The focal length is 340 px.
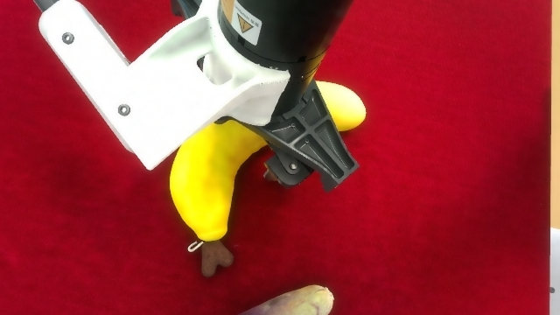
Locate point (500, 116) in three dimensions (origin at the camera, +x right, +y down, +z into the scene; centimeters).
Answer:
(21.0, -3.9, 32.7)

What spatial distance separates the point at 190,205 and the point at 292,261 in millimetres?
99

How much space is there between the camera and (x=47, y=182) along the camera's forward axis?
286 mm

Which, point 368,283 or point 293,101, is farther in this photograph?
point 368,283

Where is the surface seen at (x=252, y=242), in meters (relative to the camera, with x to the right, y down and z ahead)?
(-0.023, 0.071, 0.286)

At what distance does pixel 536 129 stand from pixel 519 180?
55 millimetres

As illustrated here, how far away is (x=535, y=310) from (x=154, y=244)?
323 mm

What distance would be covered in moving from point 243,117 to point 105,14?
0.22 metres

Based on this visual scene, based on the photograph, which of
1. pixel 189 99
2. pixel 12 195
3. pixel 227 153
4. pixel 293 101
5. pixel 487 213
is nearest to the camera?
pixel 189 99

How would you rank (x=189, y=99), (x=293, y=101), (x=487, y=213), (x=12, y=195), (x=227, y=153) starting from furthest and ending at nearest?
(x=487, y=213), (x=12, y=195), (x=227, y=153), (x=293, y=101), (x=189, y=99)

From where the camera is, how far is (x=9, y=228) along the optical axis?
0.28 meters

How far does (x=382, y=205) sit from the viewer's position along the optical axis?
30.1 cm

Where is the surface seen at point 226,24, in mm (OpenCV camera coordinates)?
(-24, -60, 156)

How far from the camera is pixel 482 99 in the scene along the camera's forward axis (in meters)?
0.33

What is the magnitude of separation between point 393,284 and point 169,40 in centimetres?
25.1

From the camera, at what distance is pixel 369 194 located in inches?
11.90

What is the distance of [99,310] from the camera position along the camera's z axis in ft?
0.88

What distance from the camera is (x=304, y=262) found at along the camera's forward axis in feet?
0.94

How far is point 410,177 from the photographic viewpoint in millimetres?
308

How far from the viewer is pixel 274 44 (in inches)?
5.72

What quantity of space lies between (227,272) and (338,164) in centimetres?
14.0

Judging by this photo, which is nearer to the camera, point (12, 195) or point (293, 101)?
point (293, 101)
